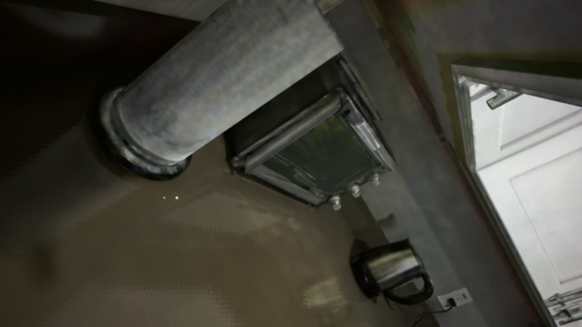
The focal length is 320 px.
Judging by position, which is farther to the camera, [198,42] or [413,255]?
[413,255]

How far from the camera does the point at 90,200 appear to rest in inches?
14.16

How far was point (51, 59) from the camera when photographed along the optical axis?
1.272 feet

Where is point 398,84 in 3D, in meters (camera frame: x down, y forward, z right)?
(-0.260, 1.066, 0.355)

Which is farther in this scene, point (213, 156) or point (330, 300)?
point (330, 300)

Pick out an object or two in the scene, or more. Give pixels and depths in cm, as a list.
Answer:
- silver electric kettle [386,261]: 98.4 cm
- paper towel roll [212,70]: 37.3 cm

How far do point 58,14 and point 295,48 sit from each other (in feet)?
0.781

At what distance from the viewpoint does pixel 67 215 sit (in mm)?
330

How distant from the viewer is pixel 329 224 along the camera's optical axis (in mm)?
1061

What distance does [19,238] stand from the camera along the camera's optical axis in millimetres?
283

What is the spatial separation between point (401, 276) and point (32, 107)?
95.9cm

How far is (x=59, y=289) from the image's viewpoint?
291mm

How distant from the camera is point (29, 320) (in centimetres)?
26.2

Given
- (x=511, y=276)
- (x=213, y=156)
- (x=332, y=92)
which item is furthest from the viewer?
(x=511, y=276)

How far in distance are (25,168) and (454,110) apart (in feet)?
2.468

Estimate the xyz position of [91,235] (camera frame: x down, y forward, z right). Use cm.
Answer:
(7.6, 34.1, -21.1)

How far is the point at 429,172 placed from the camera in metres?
1.143

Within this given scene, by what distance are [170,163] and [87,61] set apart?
0.180 meters
